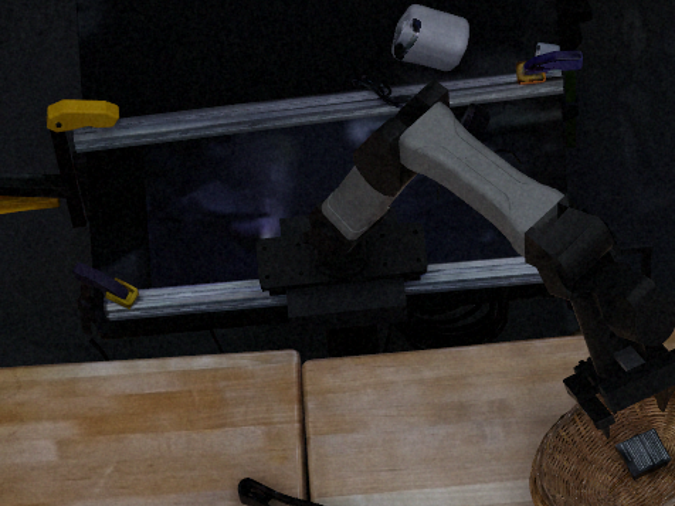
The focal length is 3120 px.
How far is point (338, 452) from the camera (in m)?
3.46
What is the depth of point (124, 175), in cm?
387.0
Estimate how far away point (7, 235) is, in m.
4.75
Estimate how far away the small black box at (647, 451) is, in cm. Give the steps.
Real size ≈ 4.8 cm
Opposite edges: (624, 463), (663, 444)
Size in pixels = √((663 − 624)² + (463 − 444)²) = 43 px
Distance = focal length × real size ÷ size in pixels = 3120 × 4.8 ÷ 43 = 348.3 cm
